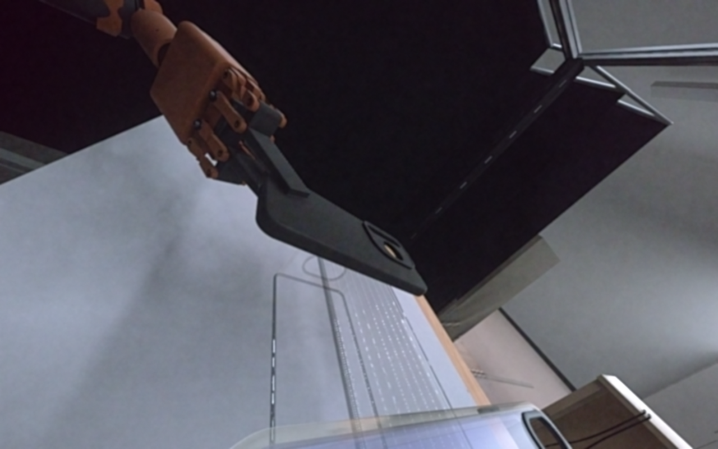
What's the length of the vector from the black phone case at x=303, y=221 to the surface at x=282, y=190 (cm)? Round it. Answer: Around 3 cm
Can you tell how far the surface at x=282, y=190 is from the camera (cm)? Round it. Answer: Around 15 cm
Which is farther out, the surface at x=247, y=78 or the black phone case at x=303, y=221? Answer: The surface at x=247, y=78
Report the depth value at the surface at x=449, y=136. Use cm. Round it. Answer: Around 136 cm
